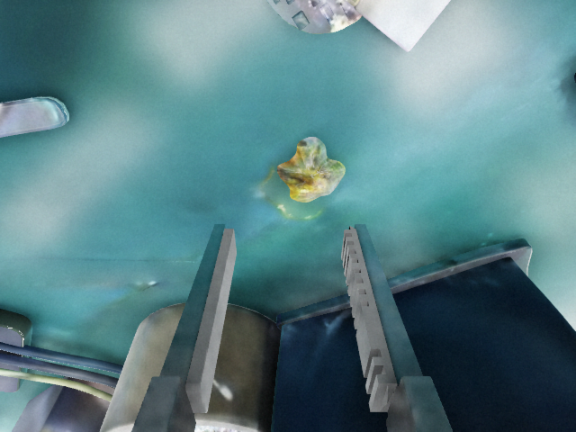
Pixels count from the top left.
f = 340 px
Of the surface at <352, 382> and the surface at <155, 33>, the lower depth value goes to the surface at <155, 33>.
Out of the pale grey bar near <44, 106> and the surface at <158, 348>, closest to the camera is the pale grey bar near <44, 106>.
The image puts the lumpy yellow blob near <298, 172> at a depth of 4.7 inches.
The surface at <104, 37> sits 3.8 inches from the camera.
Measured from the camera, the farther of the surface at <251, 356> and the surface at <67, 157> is the surface at <251, 356>.
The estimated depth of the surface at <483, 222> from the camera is 5.4 inches.
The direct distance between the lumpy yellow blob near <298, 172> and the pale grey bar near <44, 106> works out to 3.2 inches.
